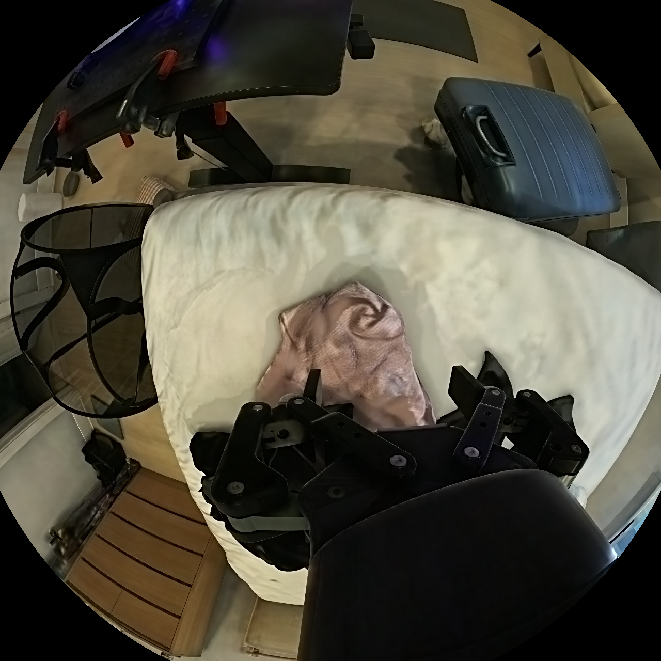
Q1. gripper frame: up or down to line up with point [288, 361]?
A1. Down

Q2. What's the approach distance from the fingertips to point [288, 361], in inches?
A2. 5.1 in

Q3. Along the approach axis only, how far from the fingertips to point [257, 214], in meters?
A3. 0.132 m

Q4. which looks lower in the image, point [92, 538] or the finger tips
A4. Point [92, 538]

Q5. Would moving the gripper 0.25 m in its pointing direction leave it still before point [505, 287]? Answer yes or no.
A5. No

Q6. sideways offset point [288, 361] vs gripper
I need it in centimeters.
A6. Left 9.4 cm

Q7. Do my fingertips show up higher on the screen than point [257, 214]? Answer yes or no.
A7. No

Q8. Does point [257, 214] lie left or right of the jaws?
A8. Left

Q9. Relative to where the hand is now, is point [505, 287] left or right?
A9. Right

